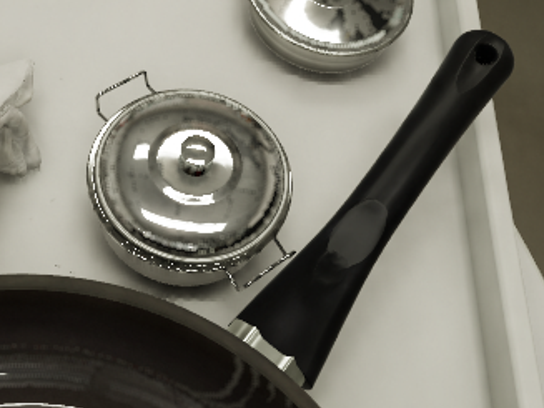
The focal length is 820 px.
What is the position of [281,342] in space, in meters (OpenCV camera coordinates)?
(0.004, 0.059, 0.351)

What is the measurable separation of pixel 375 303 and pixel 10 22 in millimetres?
256

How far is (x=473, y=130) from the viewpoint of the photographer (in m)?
0.45

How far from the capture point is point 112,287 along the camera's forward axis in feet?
1.10

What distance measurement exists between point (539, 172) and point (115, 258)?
113.1 centimetres

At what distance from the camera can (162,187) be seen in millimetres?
373

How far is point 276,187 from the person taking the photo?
390mm

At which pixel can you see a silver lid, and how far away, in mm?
[218,170], 382 mm

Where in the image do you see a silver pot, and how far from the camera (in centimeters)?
(177, 273), 38.4 centimeters

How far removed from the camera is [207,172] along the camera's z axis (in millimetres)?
380

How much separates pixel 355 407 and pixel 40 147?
206 mm

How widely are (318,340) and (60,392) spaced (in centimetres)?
11.9

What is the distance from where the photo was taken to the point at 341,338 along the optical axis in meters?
0.41

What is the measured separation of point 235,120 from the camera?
1.308 ft

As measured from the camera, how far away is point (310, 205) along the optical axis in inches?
17.27

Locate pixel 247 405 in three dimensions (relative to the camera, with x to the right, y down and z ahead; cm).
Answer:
(-1.1, 8.6, 35.3)
